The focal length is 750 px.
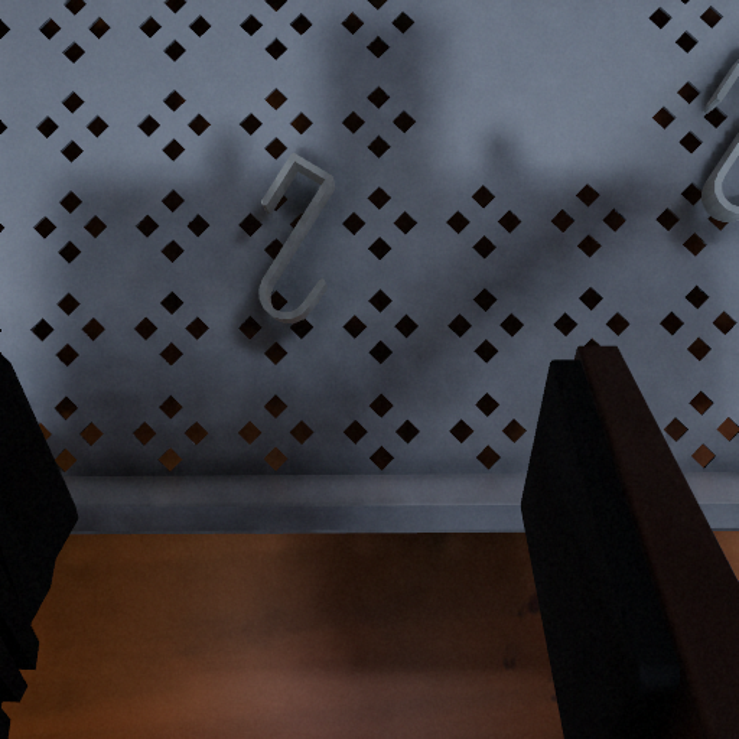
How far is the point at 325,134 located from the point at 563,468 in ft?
0.501

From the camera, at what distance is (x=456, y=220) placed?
244 millimetres

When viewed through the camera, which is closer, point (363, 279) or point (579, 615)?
point (579, 615)

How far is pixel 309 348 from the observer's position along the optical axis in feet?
0.659

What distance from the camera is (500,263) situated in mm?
201

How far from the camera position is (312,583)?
0.775ft

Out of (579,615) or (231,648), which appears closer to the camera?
(579,615)

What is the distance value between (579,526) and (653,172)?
0.160 m

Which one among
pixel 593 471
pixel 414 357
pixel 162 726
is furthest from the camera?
pixel 162 726

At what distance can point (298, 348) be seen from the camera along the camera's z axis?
20.1 cm

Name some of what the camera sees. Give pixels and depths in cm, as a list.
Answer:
- small hook [264,289]: 19.1 cm
- small hooks [715,181]: 19.1 cm

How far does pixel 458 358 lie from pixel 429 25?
0.092 m

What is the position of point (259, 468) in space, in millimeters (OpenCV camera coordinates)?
(-29, 26, 199)

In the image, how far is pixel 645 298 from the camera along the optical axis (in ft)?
0.656

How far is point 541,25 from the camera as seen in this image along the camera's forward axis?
0.206 meters

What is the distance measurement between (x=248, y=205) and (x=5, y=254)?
6.7 centimetres

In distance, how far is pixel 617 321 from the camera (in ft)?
0.789

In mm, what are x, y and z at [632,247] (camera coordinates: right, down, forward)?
(70, -33, 201)
